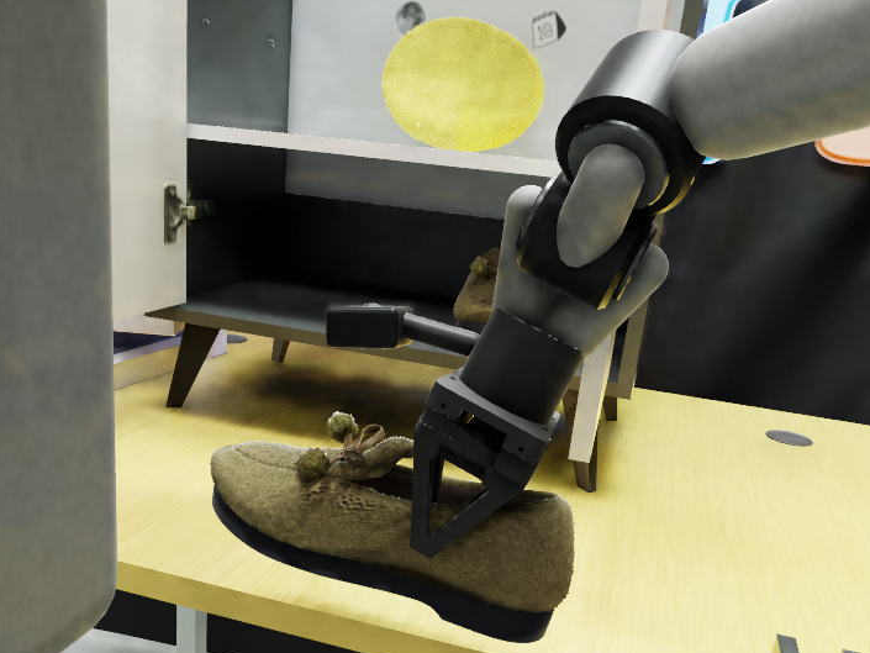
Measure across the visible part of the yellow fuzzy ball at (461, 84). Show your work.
Physical span: about 18.1 cm
Edges: (385, 64), (540, 106)
Span in pixels = sqrt((540 - 385)^2 + (106 - 64)^2) = 161 px
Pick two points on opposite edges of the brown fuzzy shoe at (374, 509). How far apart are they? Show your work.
Physical span: about 24.0 cm
Edges: (213, 452), (571, 580)
Span in pixels = sqrt((571 - 213)^2 + (580 - 452)^2) = 380 px
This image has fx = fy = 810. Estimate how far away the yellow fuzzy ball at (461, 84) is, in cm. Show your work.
Depth = focal length * physical span / span in pixels = 810 * 18.1 / 161 = 91.1 cm
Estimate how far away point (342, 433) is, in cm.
53.4
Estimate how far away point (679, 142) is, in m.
0.334
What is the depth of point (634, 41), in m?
0.358
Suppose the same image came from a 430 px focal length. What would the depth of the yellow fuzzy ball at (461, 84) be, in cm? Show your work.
Depth = focal length * physical span / span in pixels = 430 * 18.1 / 161 = 48.3 cm
